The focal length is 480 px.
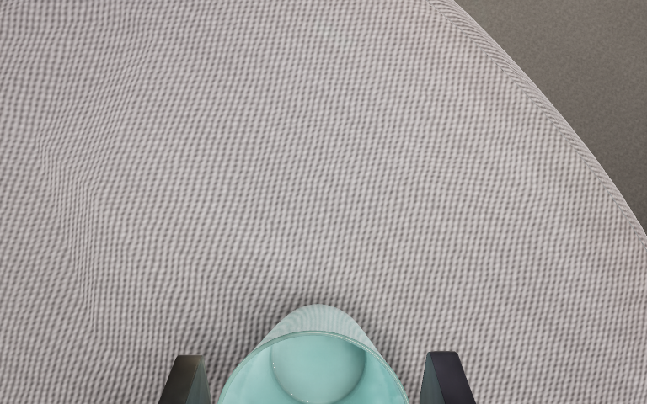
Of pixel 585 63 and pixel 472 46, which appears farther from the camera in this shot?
pixel 585 63

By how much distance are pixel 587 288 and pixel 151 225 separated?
0.555ft

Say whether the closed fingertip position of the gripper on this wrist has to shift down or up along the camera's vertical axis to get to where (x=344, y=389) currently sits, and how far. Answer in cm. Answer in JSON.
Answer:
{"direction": "down", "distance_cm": 2.2}

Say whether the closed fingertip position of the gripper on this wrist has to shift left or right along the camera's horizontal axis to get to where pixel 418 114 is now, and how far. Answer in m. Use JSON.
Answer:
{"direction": "right", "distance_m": 0.039}

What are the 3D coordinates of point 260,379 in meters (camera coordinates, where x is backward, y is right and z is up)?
(-0.160, -0.021, -0.059)

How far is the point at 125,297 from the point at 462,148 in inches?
5.58

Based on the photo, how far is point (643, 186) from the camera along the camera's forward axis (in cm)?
65.8

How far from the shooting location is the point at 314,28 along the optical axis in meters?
0.192

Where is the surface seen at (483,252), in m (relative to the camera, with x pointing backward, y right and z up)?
(-0.183, 0.061, -0.019)

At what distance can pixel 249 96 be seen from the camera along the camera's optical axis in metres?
0.189

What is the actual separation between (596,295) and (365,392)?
0.318ft

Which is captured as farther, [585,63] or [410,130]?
[585,63]

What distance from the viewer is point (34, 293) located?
0.604 feet

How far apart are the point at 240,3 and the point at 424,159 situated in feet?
0.315

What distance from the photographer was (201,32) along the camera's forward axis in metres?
0.192

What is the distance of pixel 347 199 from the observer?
18.5cm

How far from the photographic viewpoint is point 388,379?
5.21 inches

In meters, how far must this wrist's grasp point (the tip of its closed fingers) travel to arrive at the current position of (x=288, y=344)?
0.043

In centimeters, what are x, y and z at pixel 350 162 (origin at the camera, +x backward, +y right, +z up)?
(-18.7, 1.0, 1.5)

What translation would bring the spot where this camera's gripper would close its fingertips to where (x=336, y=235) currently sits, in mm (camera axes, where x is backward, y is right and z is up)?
(-47, 7, 35)

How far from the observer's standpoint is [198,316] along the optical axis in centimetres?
18.3

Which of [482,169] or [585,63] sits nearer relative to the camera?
[482,169]

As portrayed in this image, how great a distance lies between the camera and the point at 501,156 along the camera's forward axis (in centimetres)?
18.7

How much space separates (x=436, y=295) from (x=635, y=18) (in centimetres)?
69.8

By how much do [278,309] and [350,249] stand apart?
1.39 inches
